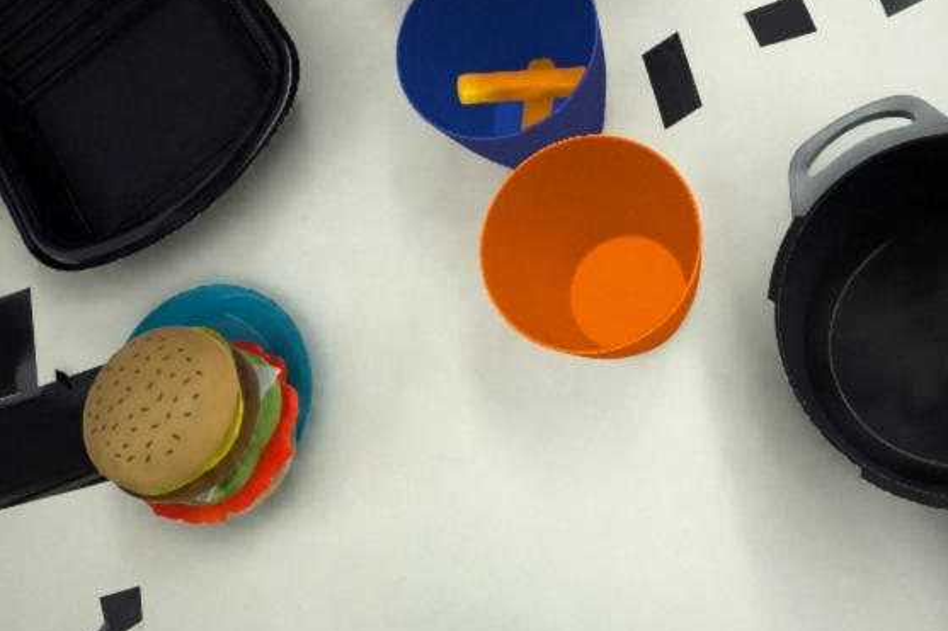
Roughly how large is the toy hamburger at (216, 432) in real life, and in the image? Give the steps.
Actual span ≈ 8.3 cm
Opposite edges: (88, 391), (292, 456)
Span in the image = √((292 − 88)² + (456 − 391)²) = 214 px
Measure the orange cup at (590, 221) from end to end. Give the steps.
Actual span ≈ 8.0 cm
Opposite edges: (590, 134), (590, 358)
Span in the image = 358 − 134 = 224 px
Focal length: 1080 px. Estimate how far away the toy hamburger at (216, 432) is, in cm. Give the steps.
Depth = focal length × actual span ÷ span in the image = 1080 × 8.3 ÷ 214 = 41.9 cm
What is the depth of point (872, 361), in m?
0.41
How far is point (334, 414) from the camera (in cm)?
46.5
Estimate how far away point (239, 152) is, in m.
0.47
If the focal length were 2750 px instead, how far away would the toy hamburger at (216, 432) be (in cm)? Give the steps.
Depth = focal length × actual span ÷ span in the image = 2750 × 8.3 ÷ 214 = 106.7 cm
